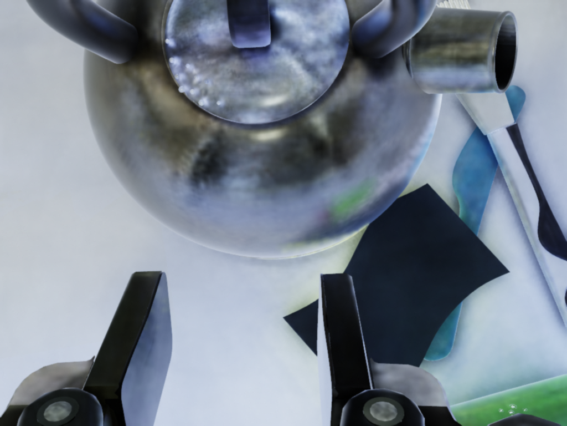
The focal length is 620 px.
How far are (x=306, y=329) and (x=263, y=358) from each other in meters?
0.039

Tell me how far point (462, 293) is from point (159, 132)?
192 mm

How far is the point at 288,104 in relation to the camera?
243 mm

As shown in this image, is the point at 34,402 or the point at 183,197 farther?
the point at 183,197

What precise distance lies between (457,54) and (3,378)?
320mm

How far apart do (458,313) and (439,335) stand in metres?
0.017

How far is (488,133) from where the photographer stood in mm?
369

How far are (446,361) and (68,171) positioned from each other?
10.17 inches

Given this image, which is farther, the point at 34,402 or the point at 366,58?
the point at 366,58

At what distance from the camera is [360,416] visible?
0.089 metres

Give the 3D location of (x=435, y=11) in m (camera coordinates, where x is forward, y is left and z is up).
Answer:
(0.264, -0.065, 0.085)

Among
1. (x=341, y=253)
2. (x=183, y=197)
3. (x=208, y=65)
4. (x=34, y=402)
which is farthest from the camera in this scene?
(x=341, y=253)

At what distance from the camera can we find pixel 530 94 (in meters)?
0.381

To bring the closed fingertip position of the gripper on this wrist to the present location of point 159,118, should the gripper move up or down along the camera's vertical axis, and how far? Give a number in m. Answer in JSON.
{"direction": "up", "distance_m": 0.061}

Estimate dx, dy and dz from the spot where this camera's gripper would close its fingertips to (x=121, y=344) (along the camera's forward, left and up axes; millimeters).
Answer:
(-28, 19, -2)

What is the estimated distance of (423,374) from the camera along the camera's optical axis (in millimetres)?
105

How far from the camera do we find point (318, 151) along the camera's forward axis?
25.8 cm

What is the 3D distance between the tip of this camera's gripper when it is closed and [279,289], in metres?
0.243

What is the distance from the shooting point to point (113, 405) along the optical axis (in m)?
0.099

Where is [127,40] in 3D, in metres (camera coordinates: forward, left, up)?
(0.255, 0.064, 0.070)

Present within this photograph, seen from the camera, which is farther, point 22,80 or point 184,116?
point 22,80

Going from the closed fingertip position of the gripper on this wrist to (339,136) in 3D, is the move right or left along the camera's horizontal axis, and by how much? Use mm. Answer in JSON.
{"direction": "right", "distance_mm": 32}

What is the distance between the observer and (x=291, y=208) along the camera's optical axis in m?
0.271

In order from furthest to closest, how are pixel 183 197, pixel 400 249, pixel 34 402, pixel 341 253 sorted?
pixel 341 253 → pixel 400 249 → pixel 183 197 → pixel 34 402

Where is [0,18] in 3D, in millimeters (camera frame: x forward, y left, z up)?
(394, 179, 123)

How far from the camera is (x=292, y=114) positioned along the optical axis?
245mm

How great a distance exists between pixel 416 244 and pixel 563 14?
0.565 ft
